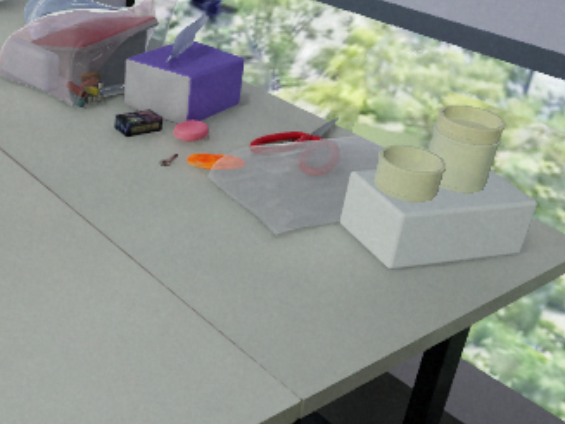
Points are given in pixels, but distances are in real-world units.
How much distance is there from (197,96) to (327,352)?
43.7 centimetres

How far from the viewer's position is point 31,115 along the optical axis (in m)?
0.92

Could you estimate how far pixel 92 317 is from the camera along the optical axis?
1.973ft

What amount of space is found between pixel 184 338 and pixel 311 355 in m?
0.10

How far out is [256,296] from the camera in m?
0.66

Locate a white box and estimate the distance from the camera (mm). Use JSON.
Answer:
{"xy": [427, 237], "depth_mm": 730}

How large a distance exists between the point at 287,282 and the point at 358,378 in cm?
11.6

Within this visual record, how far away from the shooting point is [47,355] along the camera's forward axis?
55.4 cm

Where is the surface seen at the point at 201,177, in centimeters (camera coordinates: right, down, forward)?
(-8.7, -3.7, 84.2)

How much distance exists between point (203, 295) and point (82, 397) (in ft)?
0.51

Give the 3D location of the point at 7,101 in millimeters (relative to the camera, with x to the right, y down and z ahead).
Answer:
(-339, -137, 951)

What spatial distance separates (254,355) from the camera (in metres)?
0.59

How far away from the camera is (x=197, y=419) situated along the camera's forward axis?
0.53 metres

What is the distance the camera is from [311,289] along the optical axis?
2.247 feet

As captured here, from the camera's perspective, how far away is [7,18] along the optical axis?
1254mm
